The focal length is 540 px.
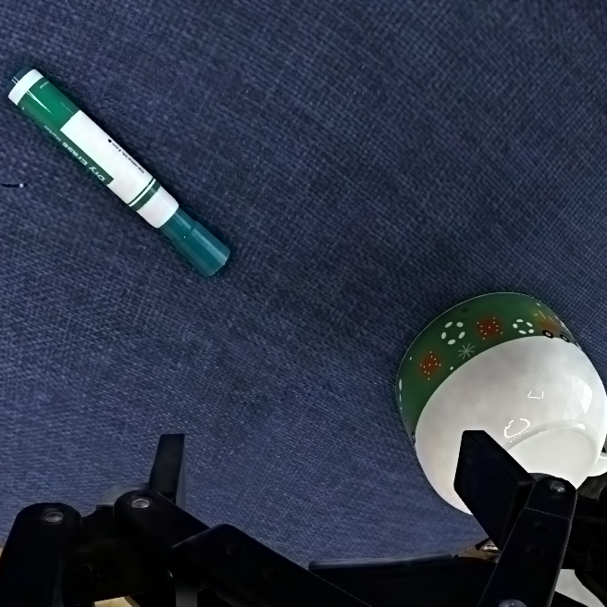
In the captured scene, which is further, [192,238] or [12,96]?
[192,238]

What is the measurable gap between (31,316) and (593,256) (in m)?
0.330

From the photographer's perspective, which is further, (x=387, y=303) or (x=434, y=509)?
(x=434, y=509)

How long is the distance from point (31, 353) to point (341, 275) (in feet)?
0.601

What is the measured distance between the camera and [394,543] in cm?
42.3

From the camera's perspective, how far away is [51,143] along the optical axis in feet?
0.752

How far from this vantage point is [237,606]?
0.249 feet

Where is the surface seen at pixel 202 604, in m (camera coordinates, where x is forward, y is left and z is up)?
(0.085, 0.017, -0.054)

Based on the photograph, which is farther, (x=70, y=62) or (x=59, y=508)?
(x=70, y=62)

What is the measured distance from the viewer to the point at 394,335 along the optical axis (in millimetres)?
310

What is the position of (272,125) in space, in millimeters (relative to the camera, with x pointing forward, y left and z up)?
(241, 13, 82)

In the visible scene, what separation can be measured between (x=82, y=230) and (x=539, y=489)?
9.10 inches

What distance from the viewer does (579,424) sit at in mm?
242

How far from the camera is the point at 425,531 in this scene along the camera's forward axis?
41.9 cm

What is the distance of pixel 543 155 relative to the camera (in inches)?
10.30

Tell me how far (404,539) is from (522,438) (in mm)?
228

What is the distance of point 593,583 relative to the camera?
0.113 m
